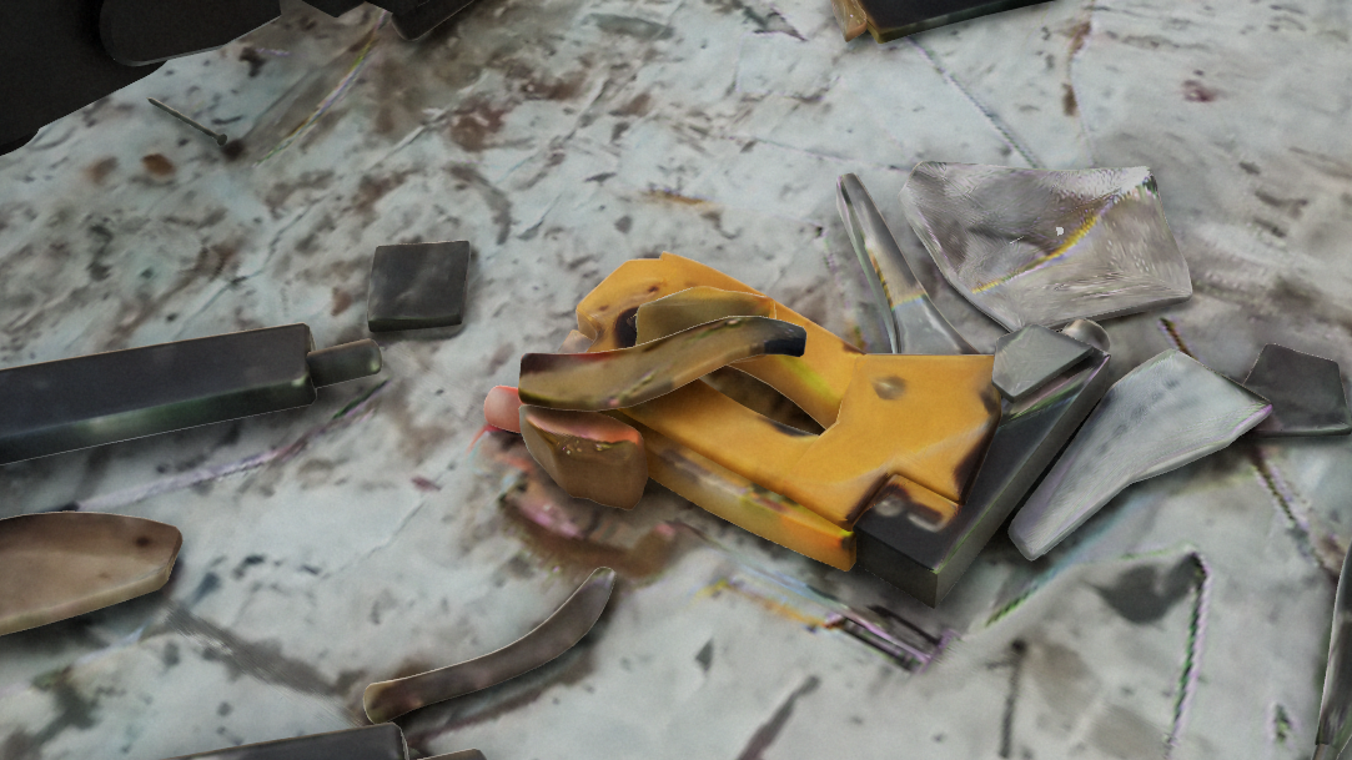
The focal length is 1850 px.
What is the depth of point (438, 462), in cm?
66.7
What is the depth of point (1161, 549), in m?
0.622
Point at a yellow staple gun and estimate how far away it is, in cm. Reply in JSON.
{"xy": [966, 462], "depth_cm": 61.7}
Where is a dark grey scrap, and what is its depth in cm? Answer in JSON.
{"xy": [1293, 387], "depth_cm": 65.1}
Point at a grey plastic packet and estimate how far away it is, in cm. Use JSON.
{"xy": [1105, 263], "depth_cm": 69.4}
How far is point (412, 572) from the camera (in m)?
0.639
